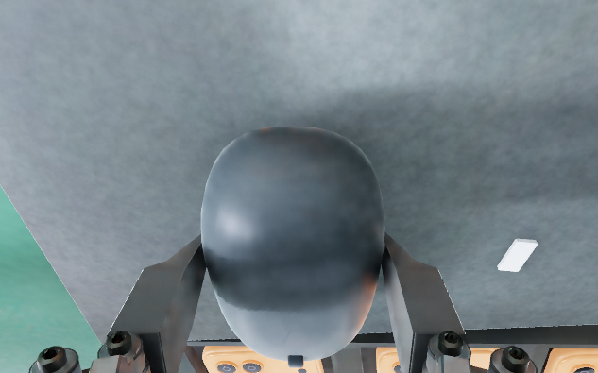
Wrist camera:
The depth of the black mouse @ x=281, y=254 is 12 cm.
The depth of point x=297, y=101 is 15 cm.
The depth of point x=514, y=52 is 14 cm.
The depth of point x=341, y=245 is 12 cm.
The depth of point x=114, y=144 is 17 cm.
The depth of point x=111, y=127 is 16 cm.
